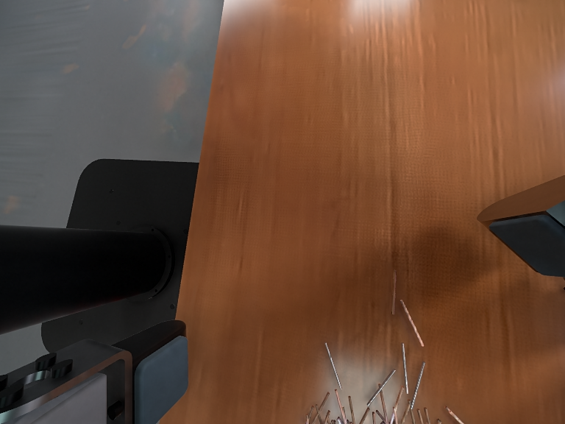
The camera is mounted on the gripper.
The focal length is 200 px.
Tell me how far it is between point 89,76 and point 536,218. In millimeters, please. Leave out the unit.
1980
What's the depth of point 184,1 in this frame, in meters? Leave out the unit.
1.194
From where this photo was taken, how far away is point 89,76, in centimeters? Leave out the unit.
125.5
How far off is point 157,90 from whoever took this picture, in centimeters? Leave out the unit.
112.9
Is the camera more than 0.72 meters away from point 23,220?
Yes.
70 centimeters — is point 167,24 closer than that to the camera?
No.
